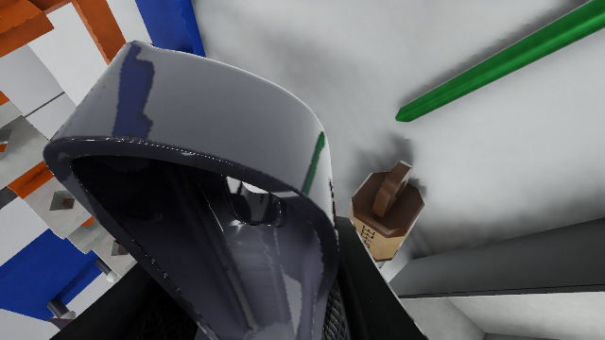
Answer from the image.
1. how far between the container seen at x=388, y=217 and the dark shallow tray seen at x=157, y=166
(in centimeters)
Estimated: 18.4 centimetres.
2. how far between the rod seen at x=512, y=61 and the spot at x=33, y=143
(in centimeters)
Estimated: 17.5 centimetres.
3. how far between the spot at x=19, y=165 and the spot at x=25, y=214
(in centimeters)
Estimated: 109.6 centimetres.
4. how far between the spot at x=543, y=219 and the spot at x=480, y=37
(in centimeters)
Estimated: 10.4 centimetres.
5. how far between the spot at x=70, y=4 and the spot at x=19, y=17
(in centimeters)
Estimated: 30.7 centimetres.
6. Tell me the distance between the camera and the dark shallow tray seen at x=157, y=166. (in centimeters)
5.2 centimetres or so.
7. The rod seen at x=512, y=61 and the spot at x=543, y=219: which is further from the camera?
I'd go with the spot at x=543, y=219.
